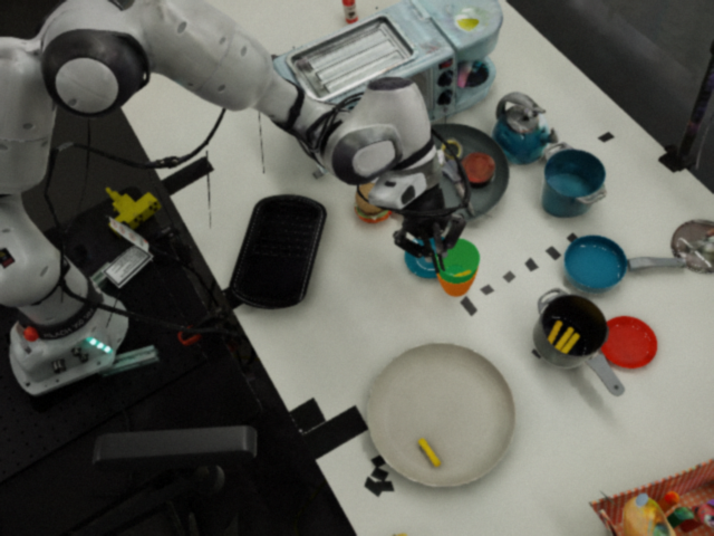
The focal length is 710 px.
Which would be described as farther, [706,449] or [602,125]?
[602,125]

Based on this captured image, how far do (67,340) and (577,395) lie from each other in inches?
34.63

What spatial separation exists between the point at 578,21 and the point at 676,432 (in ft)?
4.001

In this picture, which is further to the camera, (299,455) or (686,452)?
(299,455)

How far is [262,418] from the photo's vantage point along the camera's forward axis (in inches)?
81.18

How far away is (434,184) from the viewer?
1.127 m

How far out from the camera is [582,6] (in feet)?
6.192

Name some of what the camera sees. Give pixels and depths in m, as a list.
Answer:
- light blue kitchen appliance [370,54]: 1.388 m
- black baking tray [289,265]: 1.404 m
- teal pot [575,171]: 1.420 m
- teal kettle [527,146]: 1.419 m
- red saucer [626,340]: 1.254 m
- plate [461,428]: 1.208 m

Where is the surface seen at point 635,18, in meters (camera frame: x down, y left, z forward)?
(-0.611, -0.682, 1.735)

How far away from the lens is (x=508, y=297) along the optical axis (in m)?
1.321

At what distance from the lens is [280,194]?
4.778ft

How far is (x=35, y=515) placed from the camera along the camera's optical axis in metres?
1.207

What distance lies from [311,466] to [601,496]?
39.65 inches

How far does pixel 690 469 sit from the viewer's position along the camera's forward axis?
1.047 m

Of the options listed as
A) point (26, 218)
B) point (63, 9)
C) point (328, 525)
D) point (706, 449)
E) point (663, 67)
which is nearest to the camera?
point (63, 9)

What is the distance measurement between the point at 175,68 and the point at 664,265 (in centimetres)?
91.6

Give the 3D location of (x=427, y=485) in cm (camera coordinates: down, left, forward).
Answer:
(34.9, -11.4, 113.9)

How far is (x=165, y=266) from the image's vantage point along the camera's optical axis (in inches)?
55.98
